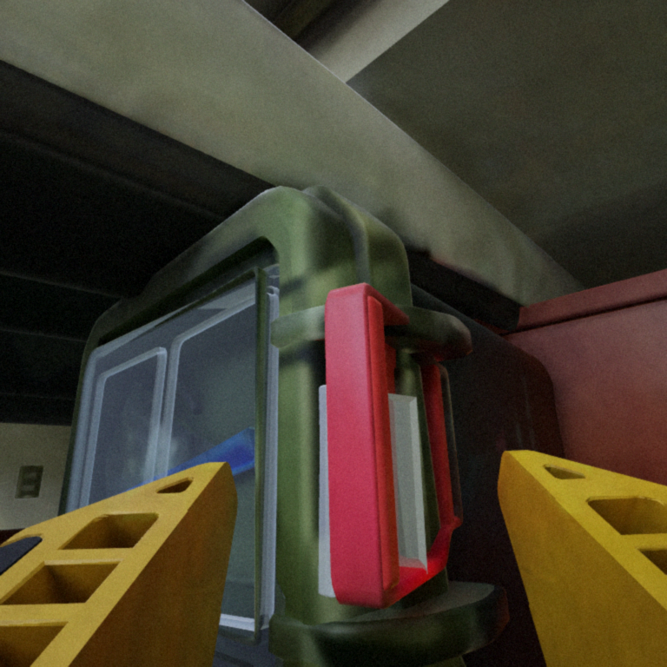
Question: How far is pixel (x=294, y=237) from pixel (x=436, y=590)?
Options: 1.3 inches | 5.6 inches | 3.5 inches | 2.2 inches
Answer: 3.5 inches

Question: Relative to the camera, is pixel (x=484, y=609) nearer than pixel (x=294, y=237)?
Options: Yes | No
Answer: Yes

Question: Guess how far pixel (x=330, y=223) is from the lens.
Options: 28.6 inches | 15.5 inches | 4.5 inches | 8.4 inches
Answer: 4.5 inches

